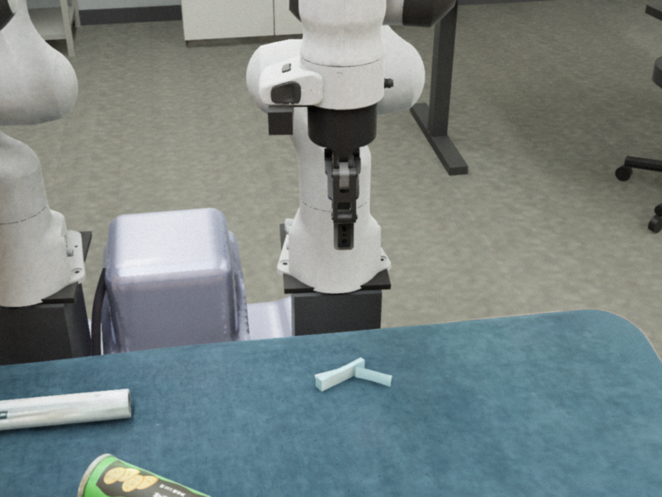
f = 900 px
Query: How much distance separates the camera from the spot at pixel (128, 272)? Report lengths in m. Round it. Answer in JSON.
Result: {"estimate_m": 1.4}
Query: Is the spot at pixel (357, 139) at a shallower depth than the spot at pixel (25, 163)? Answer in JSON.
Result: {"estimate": true}
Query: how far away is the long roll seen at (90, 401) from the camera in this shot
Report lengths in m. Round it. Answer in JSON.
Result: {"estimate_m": 1.1}
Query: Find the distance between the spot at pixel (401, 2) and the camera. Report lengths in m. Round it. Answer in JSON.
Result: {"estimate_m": 0.9}
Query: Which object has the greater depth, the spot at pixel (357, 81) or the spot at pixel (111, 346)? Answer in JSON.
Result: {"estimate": "spot at pixel (111, 346)"}
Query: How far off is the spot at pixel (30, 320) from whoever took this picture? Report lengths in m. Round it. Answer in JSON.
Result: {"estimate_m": 1.4}
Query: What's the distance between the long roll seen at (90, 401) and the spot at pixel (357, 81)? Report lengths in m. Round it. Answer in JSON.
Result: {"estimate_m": 0.6}
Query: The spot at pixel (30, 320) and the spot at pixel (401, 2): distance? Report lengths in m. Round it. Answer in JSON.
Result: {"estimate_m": 0.8}
